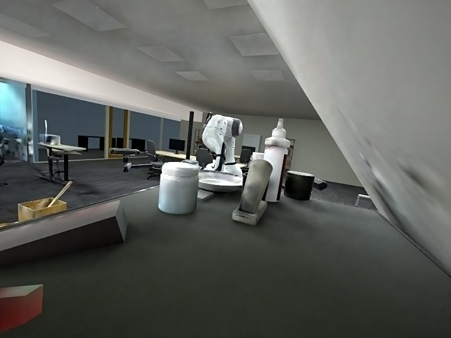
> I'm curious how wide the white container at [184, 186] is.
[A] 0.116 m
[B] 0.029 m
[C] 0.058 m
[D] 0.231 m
C
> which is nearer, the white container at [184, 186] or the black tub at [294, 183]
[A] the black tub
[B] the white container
B
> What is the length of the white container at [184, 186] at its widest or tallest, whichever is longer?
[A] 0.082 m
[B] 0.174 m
A
